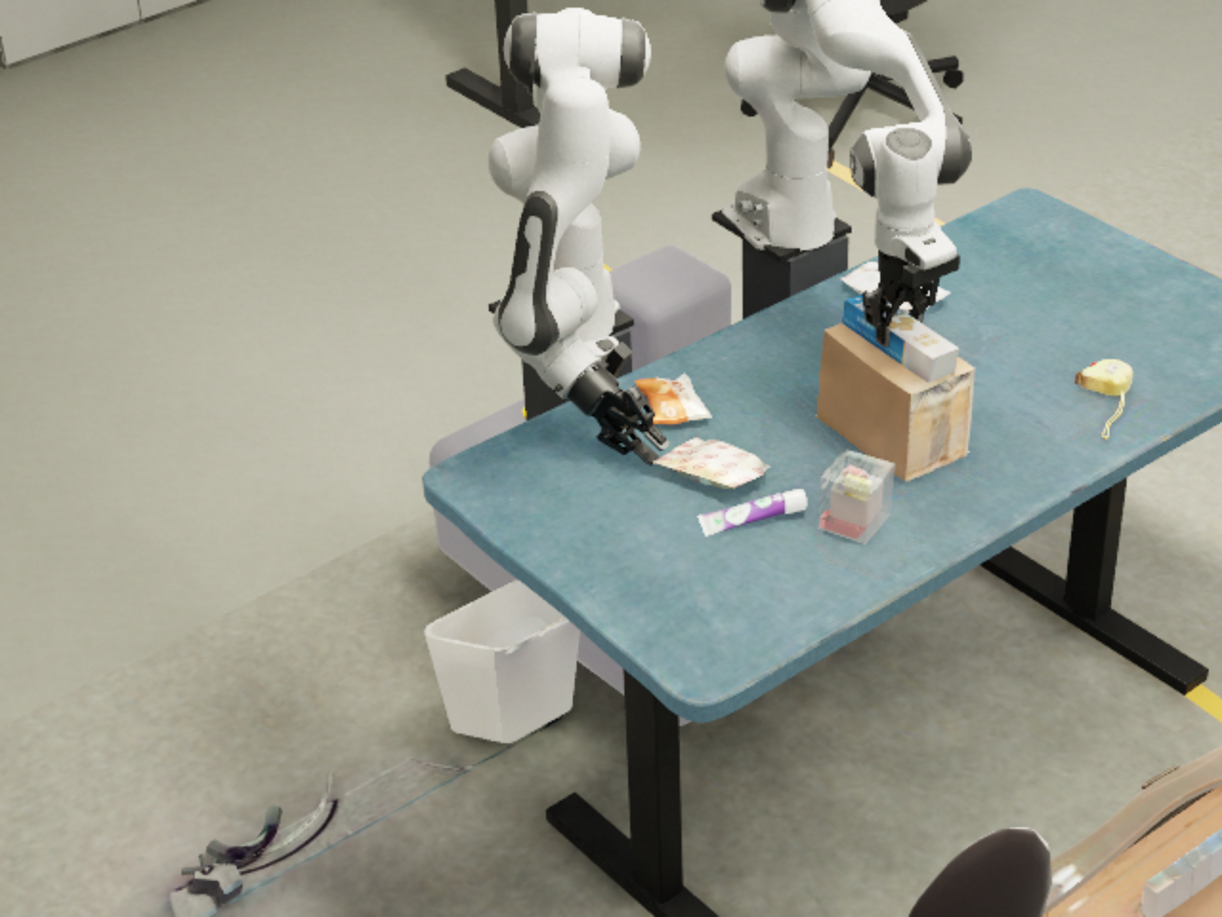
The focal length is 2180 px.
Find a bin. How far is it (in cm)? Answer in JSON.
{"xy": [493, 677], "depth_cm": 392.0}
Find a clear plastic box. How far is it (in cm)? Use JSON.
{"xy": [846, 512], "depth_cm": 325.7}
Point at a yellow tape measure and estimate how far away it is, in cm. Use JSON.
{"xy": [1098, 375], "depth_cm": 354.9}
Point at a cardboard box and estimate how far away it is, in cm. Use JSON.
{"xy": [862, 373], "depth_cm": 339.6}
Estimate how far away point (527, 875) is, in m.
3.770
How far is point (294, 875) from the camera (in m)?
3.791
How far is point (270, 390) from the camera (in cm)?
501.2
